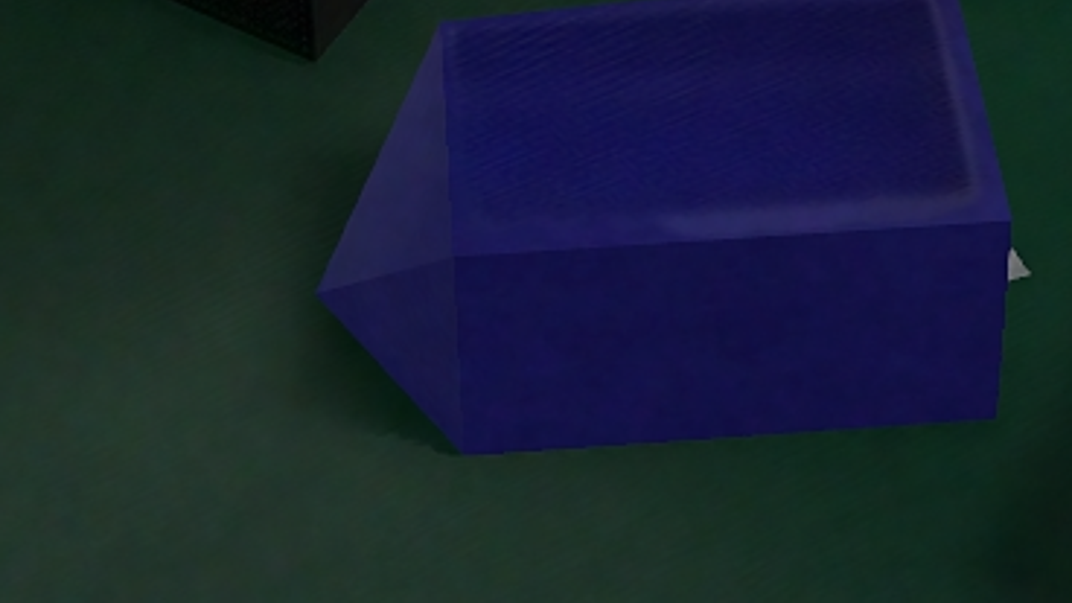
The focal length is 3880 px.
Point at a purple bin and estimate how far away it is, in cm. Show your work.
Pixel: (639, 219)
Edge pixels: (329, 261), (1004, 188)
Apparent size = √((1004 − 329)² + (261 − 188)²) = 679 px
Physical size ≈ 15.9 cm
Depth = focal length × physical size ÷ apparent size = 3880 × 15.9 ÷ 679 = 90.9 cm
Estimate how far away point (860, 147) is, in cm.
85.2
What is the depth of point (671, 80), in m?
0.870
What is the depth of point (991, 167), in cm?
84.7
